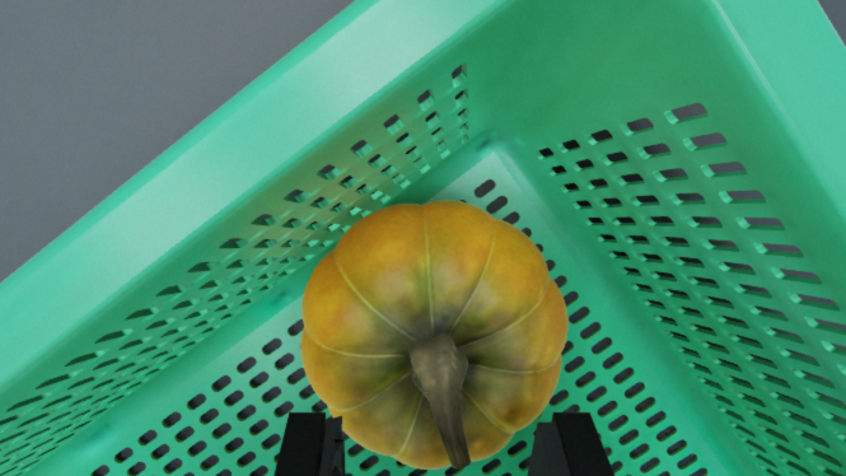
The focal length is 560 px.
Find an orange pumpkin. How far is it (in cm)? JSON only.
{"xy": [445, 281], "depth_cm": 14.5}
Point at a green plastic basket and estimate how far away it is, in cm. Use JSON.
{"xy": [83, 336], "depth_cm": 10.2}
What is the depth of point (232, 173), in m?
0.092
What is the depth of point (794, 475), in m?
0.181
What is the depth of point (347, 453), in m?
0.208
